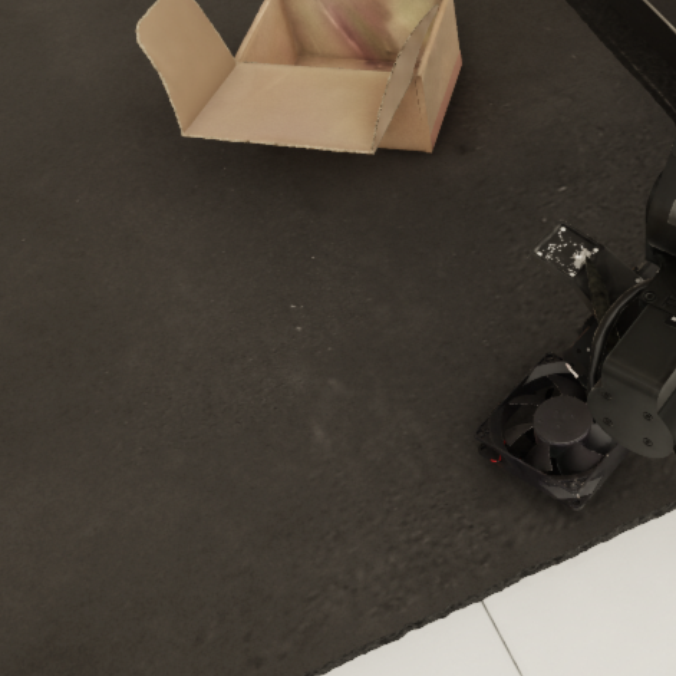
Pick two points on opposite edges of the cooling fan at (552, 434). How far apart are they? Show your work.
True size ≈ 9.8 cm
Opposite edges: (508, 393), (603, 482)
Apparent size = √((603 − 508)² + (482 − 393)²) = 130 px
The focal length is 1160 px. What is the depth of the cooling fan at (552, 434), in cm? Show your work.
Distance from the camera = focal length × true size ÷ apparent size = 1160 × 9.8 ÷ 130 = 87.4 cm
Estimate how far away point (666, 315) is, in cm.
63.8
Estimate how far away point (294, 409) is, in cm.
90.4
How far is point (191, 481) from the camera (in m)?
0.873
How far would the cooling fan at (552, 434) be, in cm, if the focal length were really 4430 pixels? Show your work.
Distance from the camera = focal length × true size ÷ apparent size = 4430 × 9.8 ÷ 130 = 334.0 cm
